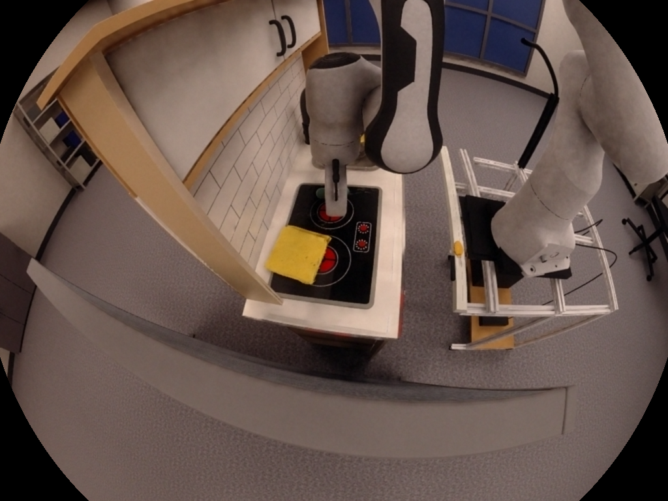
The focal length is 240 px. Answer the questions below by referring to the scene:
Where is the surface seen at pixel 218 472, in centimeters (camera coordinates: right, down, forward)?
(-53.2, 102.5, 68.6)

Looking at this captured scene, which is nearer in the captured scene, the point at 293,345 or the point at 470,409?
the point at 470,409

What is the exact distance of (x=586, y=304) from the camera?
858 millimetres

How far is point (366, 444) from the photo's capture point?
0.397ft

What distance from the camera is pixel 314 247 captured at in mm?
457

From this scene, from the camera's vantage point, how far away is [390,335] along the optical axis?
0.375 meters

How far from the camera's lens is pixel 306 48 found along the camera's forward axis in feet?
1.629

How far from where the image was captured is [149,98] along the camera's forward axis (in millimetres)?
112

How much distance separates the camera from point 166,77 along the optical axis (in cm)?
11.8

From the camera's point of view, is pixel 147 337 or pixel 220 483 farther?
pixel 220 483

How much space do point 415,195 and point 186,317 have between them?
4.740ft

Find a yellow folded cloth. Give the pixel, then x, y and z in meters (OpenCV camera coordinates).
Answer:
(301, 252), at (-0.061, 0.004, 0.454)

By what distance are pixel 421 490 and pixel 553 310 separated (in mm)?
914

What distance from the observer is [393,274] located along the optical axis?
42.7 centimetres

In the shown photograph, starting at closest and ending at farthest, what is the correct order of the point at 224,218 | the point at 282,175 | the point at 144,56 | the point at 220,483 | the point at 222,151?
1. the point at 144,56
2. the point at 222,151
3. the point at 224,218
4. the point at 282,175
5. the point at 220,483

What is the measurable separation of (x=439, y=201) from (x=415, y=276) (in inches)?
19.95

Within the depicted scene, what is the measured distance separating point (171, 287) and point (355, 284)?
125.2cm

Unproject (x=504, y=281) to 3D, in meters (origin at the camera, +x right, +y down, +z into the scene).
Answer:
(0.732, 0.133, 0.852)
